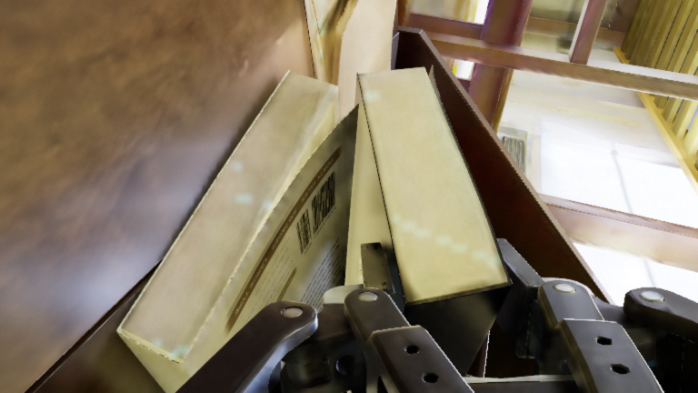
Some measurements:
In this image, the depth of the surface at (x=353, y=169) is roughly two hundred thirty millimetres.
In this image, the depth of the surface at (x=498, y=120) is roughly nine hundred forty-two millimetres.
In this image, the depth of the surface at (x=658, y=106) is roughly one thousand seven hundred forty-two millimetres.
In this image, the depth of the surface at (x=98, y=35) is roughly one hundred twenty-five millimetres.
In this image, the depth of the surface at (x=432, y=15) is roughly nine hundred fifteen millimetres.
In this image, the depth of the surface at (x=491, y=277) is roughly one hundred thirty-nine millimetres.
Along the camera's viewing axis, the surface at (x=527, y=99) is one thousand eight hundred nine millimetres out.
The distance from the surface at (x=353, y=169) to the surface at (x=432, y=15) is seven hundred sixty-eight millimetres.
